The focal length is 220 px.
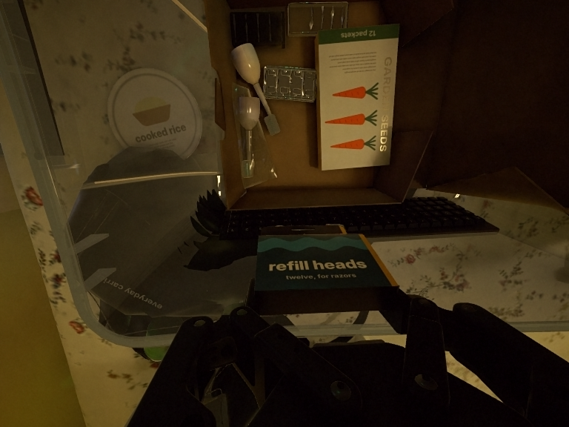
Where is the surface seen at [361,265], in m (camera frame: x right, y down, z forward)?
(0.049, 0.033, 0.139)

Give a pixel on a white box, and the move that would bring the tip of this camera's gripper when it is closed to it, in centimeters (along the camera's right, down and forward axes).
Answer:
[358,81], offset (8.5, -24.2, 14.9)

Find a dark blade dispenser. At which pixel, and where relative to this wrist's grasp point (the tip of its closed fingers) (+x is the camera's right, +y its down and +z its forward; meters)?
(274, 37), offset (-0.036, -0.304, 0.148)

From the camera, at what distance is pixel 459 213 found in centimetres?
35.7

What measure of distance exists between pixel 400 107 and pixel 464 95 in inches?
3.17

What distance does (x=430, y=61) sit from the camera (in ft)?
1.060

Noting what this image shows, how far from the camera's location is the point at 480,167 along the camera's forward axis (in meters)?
0.316

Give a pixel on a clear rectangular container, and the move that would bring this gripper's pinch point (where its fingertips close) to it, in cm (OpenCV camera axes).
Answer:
(298,17), offset (-0.1, -33.1, 14.5)

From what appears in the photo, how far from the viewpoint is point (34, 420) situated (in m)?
0.675

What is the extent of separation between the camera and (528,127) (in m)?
0.267

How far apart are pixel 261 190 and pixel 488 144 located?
34.1 cm

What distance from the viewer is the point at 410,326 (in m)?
0.089

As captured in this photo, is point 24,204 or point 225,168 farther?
point 24,204

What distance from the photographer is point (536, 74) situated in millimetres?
253

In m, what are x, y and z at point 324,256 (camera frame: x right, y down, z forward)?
(0.027, 0.029, 0.146)

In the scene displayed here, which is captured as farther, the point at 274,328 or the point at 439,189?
the point at 439,189

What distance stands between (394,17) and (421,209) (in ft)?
0.937

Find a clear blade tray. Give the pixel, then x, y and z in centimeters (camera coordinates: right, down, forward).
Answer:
[281, 77], at (-0.4, -20.5, 32.8)

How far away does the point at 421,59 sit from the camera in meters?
0.325

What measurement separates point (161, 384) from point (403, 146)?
1.236ft

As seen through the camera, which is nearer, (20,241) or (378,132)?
(378,132)
